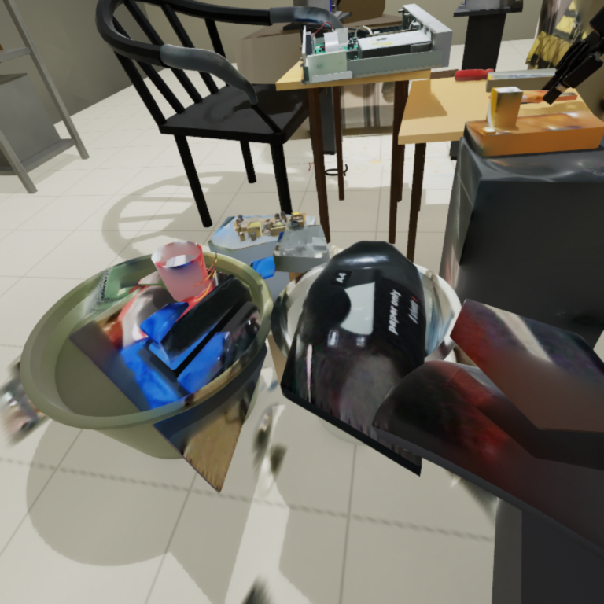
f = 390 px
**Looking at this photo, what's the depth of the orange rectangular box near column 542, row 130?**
around 0.669 metres

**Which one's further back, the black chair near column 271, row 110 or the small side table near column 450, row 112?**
the black chair

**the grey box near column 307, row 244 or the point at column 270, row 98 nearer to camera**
the grey box near column 307, row 244

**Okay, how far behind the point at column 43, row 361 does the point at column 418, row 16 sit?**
around 0.259 metres

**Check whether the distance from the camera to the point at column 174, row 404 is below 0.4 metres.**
no

